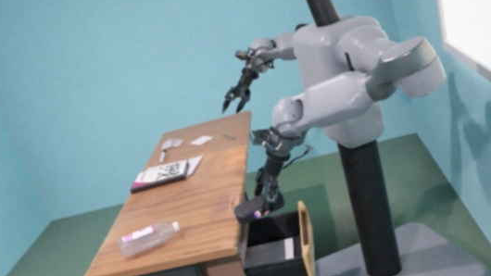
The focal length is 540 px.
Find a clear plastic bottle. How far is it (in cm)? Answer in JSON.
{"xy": [153, 238], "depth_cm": 164.0}
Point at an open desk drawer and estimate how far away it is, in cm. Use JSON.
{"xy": [287, 227], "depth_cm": 196.9}
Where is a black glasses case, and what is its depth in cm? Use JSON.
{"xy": [249, 209], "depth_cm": 155.1}
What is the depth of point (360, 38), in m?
1.40
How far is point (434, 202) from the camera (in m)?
2.83
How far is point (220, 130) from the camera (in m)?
2.61
